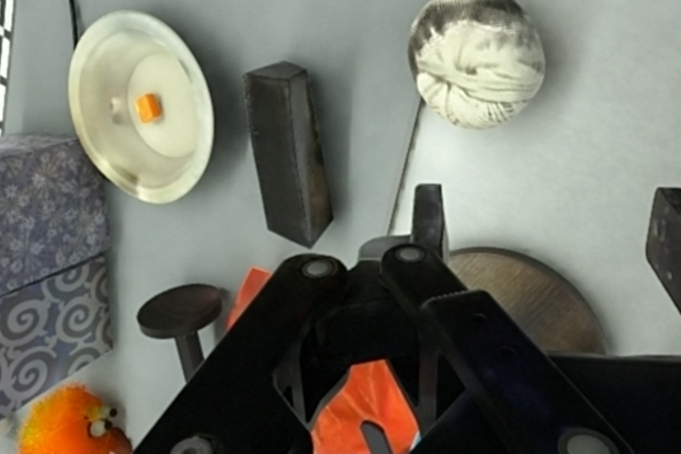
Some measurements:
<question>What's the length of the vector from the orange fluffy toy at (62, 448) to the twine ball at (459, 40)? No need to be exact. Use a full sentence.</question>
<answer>Between the orange fluffy toy at (62, 448) and the twine ball at (459, 40), the distance is 55 centimetres.</answer>
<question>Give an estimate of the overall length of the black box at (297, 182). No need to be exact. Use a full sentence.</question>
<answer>The actual length of the black box at (297, 182) is close to 14 centimetres.</answer>
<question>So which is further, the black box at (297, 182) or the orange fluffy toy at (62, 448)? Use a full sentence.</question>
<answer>Of the black box at (297, 182) and the orange fluffy toy at (62, 448), the more distant from the viewpoint is the orange fluffy toy.</answer>
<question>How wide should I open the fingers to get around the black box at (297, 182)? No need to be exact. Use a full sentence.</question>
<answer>The black box at (297, 182) measures 5 centimetres across.</answer>
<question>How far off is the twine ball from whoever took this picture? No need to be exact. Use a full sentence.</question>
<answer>Relative to the camera, the twine ball sits at a depth of 36 centimetres.</answer>
